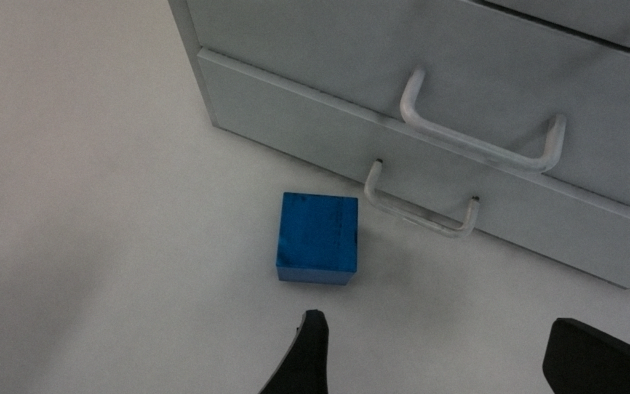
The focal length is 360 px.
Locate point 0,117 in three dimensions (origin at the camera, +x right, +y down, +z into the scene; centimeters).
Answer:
(-25.5, -6.5, 29.4)

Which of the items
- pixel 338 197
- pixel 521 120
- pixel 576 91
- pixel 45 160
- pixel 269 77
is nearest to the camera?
pixel 576 91

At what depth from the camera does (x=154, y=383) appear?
0.742ft

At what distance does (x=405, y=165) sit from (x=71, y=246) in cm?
23.7

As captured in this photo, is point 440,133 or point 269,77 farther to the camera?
point 269,77

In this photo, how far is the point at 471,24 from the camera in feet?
0.446

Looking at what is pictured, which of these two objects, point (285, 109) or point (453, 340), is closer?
point (285, 109)

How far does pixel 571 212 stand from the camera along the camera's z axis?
19.9cm

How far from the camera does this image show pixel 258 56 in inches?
7.84

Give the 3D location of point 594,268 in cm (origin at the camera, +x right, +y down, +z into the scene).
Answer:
(18.4, 4.7, 24.0)

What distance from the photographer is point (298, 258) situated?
0.701 feet

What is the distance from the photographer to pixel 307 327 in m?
0.097

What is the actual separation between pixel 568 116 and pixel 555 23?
4.4 cm

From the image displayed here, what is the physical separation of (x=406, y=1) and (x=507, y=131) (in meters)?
0.081

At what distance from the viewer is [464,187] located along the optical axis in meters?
0.218

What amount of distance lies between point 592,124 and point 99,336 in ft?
0.967

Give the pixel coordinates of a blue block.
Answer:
(312, 228)

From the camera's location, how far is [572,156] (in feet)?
0.562
